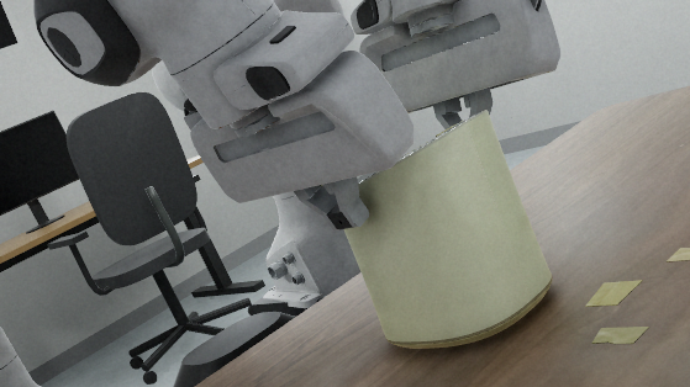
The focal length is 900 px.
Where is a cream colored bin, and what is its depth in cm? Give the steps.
Position in the image: (440, 206)
Edge pixels: (408, 153), (479, 333)
Span in pixels = √((479 − 408)² + (333 − 153)²) = 193 px
Real span ≈ 15.1 cm
Depth = focal length × real span ÷ span in pixels = 900 × 15.1 ÷ 193 = 70.4 cm
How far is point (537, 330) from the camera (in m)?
0.685
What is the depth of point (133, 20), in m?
0.591
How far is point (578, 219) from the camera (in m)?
0.903
